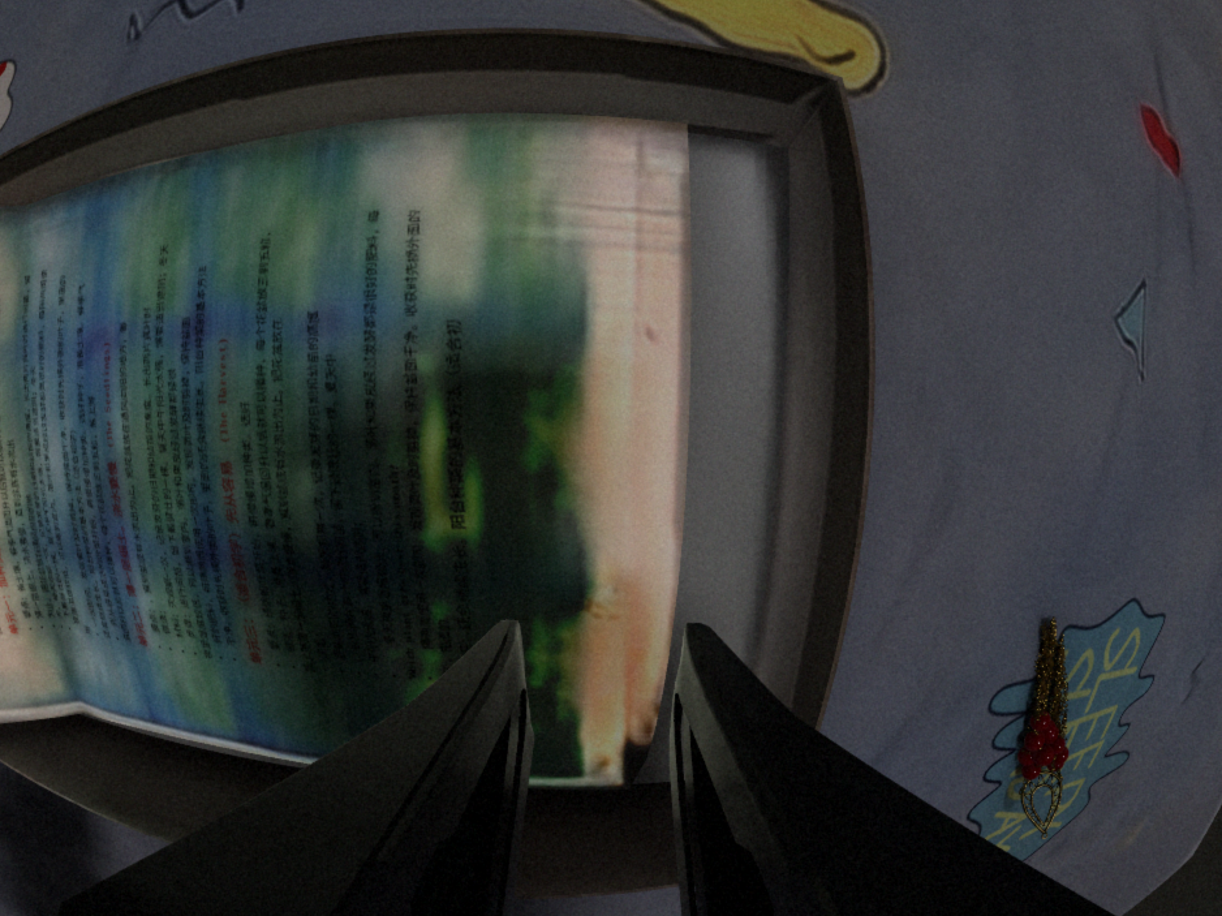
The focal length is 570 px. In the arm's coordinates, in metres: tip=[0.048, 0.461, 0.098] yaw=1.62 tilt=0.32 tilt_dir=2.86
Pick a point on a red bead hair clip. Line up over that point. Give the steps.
Red bead hair clip: pixel (1054, 748)
Spot straight below the gripper: (581, 574)
Offset right in the picture: about 0.194 m
Offset up in the picture: about -0.091 m
Picture right, in the arm's axes = (cos(yaw), sin(yaw)) = (cos(1.62), sin(1.62)) = (-0.049, 0.999)
Picture up, in the arm's axes = (-sin(yaw), cos(yaw)) = (-0.999, -0.049)
Move = offset right * picture right + offset up * picture up = 0.194 * (-0.049, 0.999) + (-0.091) * (-0.999, -0.049) = (0.081, 0.198) m
Goal = tip + move = (0.048, 0.461) + (0.081, 0.198) = (0.129, 0.659) m
Distance to move = sqrt(0.081^2 + 0.198^2) = 0.214 m
Already lined up (within 0.02 m)? 0.214 >= 0.02, so no
